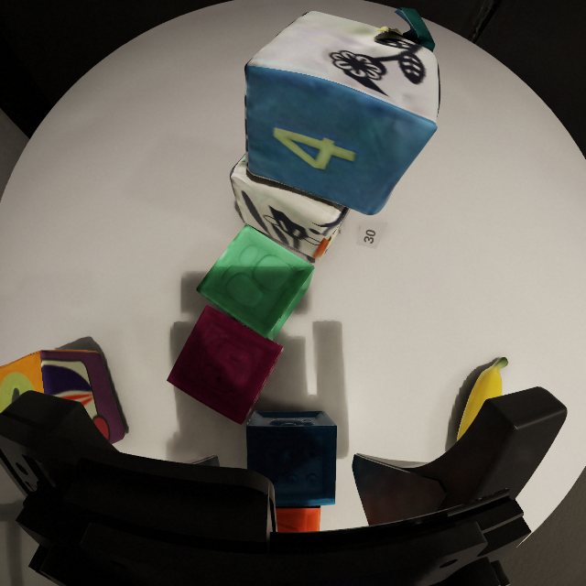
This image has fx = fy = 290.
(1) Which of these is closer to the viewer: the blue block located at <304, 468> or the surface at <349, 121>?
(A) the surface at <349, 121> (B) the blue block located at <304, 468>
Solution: A
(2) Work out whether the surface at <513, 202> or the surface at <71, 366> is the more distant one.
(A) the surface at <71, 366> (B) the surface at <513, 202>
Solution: B
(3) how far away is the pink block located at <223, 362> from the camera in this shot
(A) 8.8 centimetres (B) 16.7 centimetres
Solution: B
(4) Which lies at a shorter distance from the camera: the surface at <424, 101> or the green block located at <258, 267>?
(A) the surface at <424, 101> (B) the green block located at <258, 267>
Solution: A
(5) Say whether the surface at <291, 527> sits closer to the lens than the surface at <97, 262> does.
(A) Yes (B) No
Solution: A
